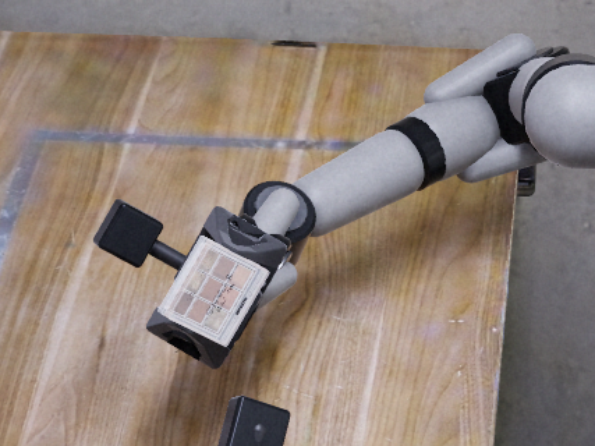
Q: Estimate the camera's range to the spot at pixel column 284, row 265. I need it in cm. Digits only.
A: 228
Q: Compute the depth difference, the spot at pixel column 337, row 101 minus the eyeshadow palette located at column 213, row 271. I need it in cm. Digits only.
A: 72
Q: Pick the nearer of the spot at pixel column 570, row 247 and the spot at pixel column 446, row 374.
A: spot at pixel column 446, row 374
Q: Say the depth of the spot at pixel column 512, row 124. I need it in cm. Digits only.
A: 243
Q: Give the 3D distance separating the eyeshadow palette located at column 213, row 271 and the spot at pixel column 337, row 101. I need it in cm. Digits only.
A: 74
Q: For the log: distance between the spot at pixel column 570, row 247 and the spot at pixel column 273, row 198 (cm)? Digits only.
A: 78
